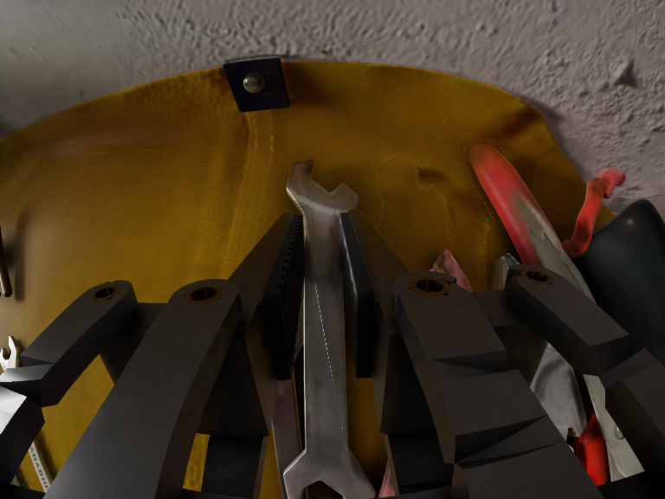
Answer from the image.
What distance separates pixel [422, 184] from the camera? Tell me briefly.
From the viewpoint of this photo, pixel [422, 184] is 13.8cm away.

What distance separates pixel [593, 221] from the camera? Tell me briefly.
From the viewpoint of this photo, pixel [593, 221] is 9.1cm away.

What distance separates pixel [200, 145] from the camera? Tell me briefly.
From the viewpoint of this photo, pixel [200, 145] is 14.5cm away.

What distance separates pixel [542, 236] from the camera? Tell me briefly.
From the viewpoint of this photo, pixel [542, 236] is 10.8cm away.

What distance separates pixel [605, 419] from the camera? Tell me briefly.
From the viewpoint of this photo, pixel [605, 419] is 6.7cm away.

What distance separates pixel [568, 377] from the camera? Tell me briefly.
From the viewpoint of this photo, pixel [568, 377] is 8.7cm away.

